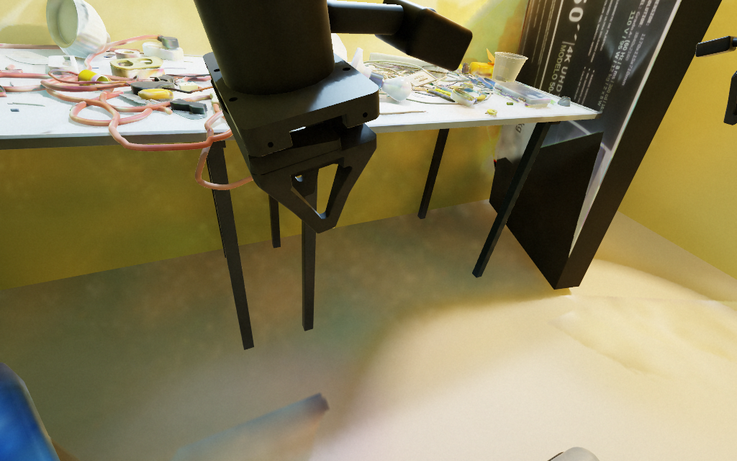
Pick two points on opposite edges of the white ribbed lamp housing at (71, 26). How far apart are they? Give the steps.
Real size ≈ 12.6 cm
Opposite edges: (51, 37), (97, 14)
Size in the image = √((97 − 51)² + (37 − 14)²) = 51 px
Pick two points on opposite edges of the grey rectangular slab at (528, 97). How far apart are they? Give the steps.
Real size ≈ 17.1 cm
Opposite edges: (495, 83), (547, 105)
Size in the image = √((547 − 495)² + (105 − 83)²) = 56 px
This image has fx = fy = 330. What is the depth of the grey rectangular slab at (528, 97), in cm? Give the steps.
Depth = focal length × real size / size in the image = 330 × 17.1 / 56 = 100.8 cm
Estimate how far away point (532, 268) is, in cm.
156.6
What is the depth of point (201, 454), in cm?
83.0
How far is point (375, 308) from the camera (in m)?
1.263
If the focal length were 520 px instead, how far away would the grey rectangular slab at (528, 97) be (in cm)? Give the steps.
Depth = focal length × real size / size in the image = 520 × 17.1 / 56 = 158.8 cm
